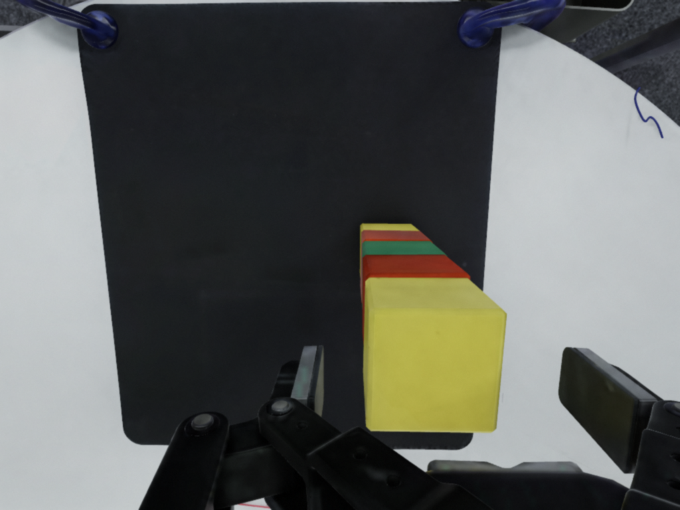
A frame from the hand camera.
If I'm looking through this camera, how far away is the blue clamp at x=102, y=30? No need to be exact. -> Approximately 0.35 m.
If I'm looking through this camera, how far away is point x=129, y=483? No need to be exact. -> Approximately 0.46 m.
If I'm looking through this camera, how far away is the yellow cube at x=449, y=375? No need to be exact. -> Approximately 0.15 m.
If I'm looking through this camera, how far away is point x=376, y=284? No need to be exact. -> Approximately 0.18 m.
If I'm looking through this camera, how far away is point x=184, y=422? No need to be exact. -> Approximately 0.10 m.
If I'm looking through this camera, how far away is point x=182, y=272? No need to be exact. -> Approximately 0.41 m.
